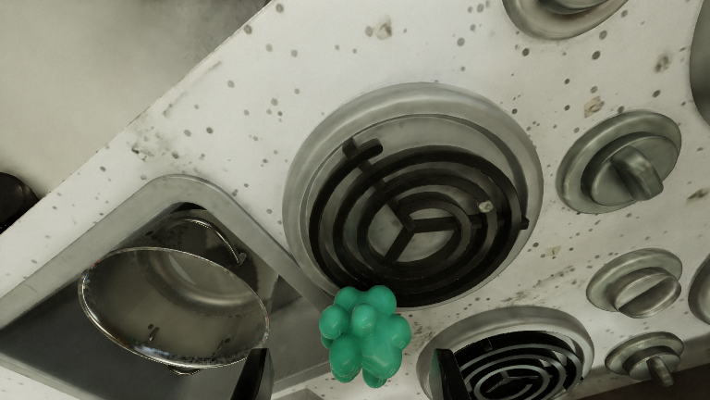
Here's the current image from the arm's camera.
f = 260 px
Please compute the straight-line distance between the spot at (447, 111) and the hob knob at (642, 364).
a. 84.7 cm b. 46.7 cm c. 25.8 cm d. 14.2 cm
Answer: c
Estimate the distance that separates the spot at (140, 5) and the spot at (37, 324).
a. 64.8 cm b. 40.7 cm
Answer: a
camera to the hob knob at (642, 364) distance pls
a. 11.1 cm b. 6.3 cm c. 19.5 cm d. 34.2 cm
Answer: c
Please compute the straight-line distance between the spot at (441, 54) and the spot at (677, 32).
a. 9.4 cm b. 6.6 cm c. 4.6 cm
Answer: a
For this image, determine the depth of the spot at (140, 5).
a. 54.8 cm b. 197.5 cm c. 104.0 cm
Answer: a
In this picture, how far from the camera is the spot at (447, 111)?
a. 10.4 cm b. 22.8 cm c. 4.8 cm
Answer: a
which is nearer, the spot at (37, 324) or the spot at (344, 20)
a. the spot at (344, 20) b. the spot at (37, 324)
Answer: a
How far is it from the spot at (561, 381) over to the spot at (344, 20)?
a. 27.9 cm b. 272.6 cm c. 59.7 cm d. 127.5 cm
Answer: a
